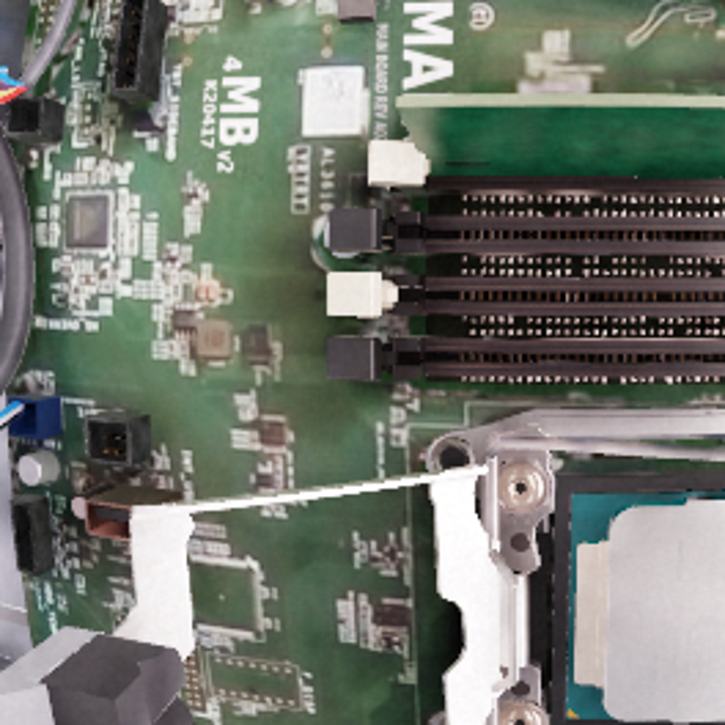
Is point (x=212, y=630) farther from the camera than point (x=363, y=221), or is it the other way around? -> point (x=212, y=630)
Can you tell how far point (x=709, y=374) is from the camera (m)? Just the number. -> 0.121
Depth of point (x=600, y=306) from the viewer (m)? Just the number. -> 0.125
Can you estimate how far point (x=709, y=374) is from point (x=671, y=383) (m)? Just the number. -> 0.009
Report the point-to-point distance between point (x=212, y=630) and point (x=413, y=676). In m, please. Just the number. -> 0.042
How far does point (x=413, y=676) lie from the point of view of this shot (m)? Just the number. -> 0.146
